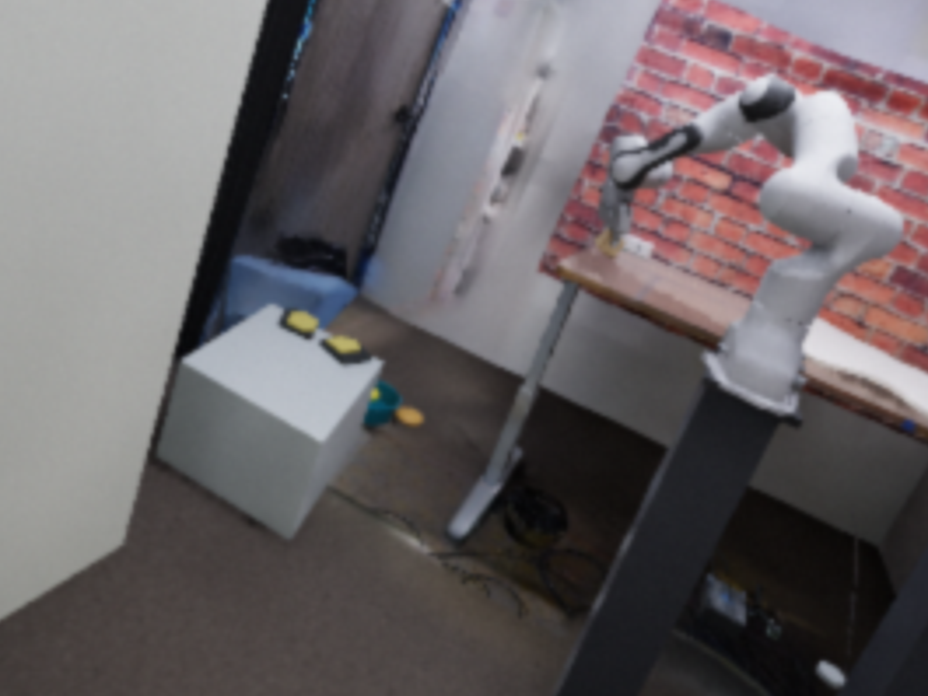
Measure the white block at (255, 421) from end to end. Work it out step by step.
Real size: about 59.7 cm
Opposite edges: (212, 489), (318, 322)
Size in the image = sqrt((318 - 212)^2 + (489 - 322)^2) = 198 px
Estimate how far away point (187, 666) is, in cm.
132.3
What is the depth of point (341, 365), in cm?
207.5
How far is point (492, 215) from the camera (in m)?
3.27
